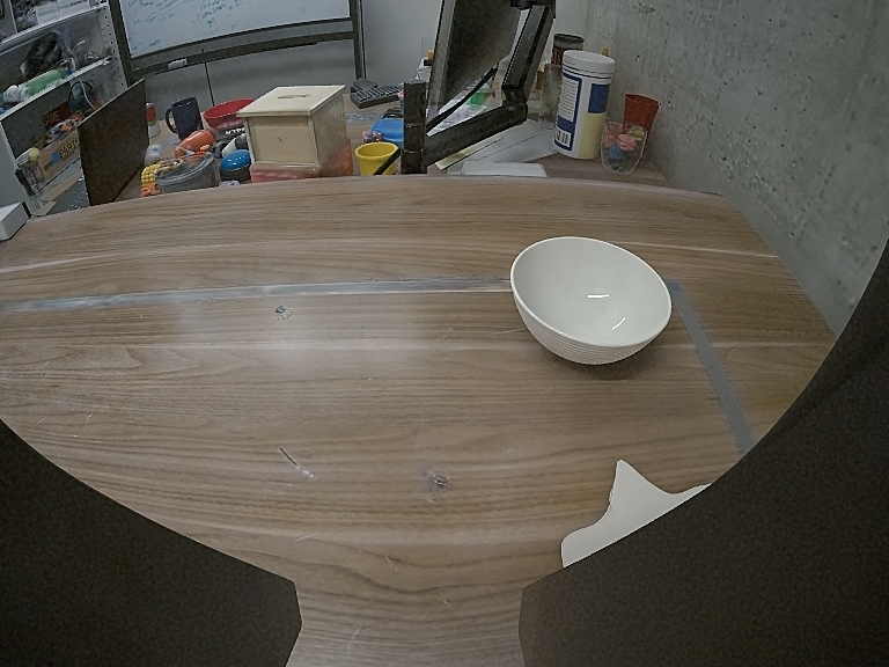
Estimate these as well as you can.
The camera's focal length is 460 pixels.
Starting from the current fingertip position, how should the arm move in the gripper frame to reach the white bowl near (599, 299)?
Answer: right: 0.156m, up: 0.051m, forward: 0.355m
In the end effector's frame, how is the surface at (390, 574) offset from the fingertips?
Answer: left: 0.028m, down: 0.122m, forward: 0.181m
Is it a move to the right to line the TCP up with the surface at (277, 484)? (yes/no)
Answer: no
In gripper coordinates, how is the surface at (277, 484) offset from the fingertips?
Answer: left: 0.116m, down: 0.081m, forward: 0.227m
